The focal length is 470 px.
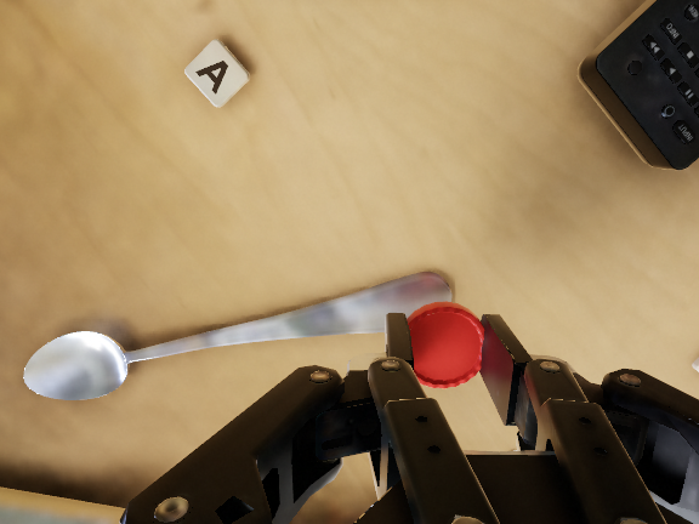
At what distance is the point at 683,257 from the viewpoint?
203mm

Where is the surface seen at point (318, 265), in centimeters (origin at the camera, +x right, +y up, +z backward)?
(-1.4, -0.1, -20.9)

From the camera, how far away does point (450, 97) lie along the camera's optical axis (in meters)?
0.189

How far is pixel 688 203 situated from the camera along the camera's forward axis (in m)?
0.197

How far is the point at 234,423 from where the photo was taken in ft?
0.327

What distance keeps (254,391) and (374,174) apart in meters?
0.117

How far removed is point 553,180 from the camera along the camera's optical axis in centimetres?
19.6

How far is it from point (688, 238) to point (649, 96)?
0.247 feet

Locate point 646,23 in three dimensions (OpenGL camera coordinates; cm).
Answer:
(10.1, 8.1, -15.6)

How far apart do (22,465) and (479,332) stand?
0.234 meters

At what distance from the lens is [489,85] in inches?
7.38

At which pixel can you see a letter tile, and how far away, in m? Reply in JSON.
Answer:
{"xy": [209, 66], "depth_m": 0.185}

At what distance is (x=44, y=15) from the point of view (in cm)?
18.7

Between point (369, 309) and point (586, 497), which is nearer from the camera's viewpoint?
point (586, 497)

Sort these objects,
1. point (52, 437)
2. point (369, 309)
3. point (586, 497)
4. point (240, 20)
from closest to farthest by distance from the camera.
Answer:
1. point (586, 497)
2. point (240, 20)
3. point (369, 309)
4. point (52, 437)

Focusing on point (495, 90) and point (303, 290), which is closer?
point (495, 90)

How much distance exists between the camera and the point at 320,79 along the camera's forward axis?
0.189 m

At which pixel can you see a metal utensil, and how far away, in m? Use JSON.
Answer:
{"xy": [57, 375], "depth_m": 0.219}
